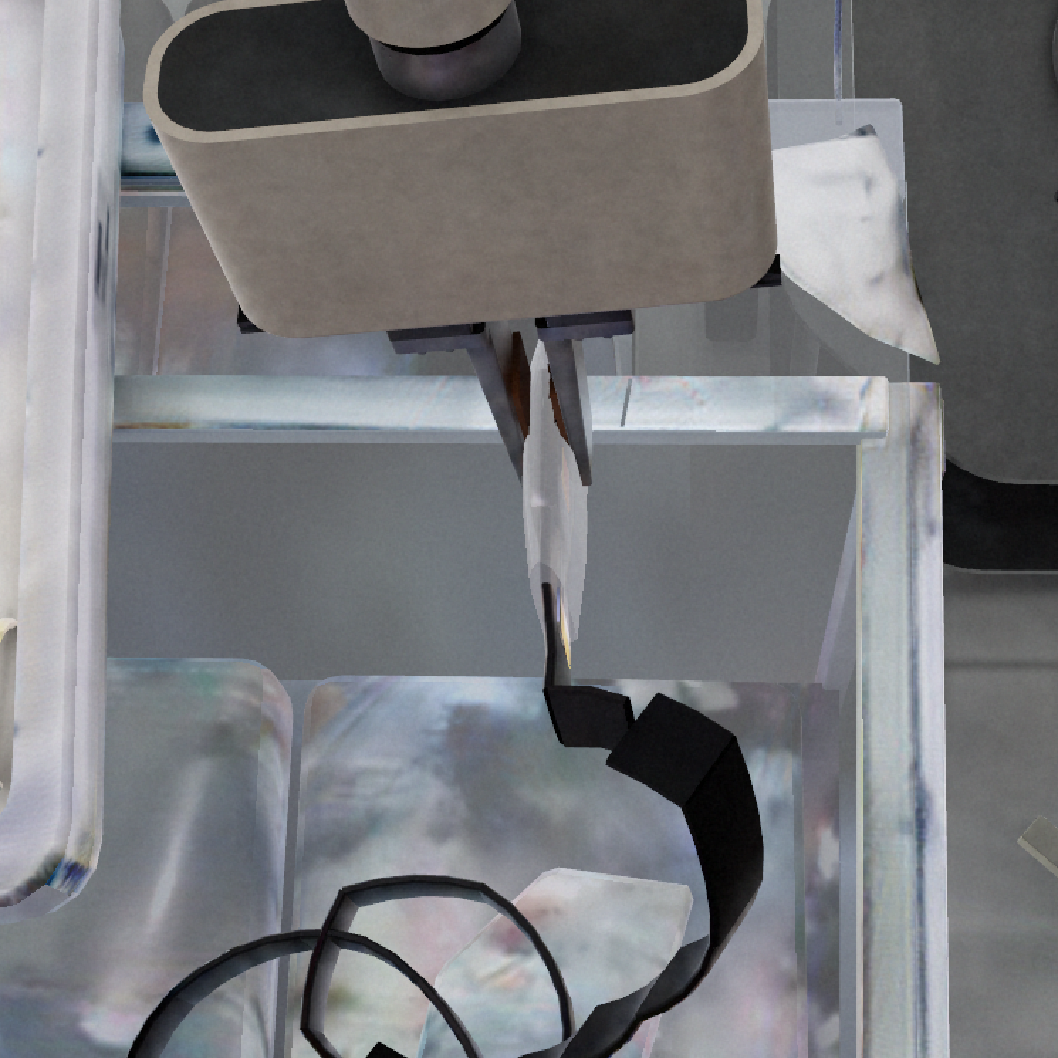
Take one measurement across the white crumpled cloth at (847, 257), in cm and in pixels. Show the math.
Physical span ≈ 5.2 cm
Edges: (784, 272), (908, 243)
Apparent span = sqrt((908 - 784)^2 + (272 - 243)^2) = 127 px
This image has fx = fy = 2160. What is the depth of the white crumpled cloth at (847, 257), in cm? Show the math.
Depth = focal length * physical span / apparent span = 2160 * 5.2 / 127 = 88.4 cm
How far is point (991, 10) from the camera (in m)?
1.538
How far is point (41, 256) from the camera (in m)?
0.817
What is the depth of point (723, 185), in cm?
54.0
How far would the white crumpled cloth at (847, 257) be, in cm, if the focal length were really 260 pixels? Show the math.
Depth = focal length * physical span / apparent span = 260 * 5.2 / 127 = 10.6 cm
